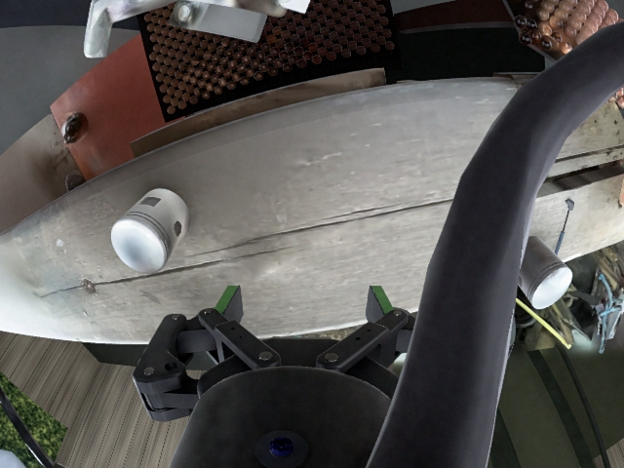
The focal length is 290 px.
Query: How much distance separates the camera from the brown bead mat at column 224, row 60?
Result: 18.5 inches
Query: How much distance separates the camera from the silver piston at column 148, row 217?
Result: 9.6 inches
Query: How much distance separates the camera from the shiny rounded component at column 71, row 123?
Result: 26.9 inches
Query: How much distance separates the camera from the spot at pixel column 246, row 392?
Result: 2.6 inches
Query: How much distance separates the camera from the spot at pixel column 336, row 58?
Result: 19.0 inches
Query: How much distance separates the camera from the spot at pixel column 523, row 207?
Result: 2.0 inches
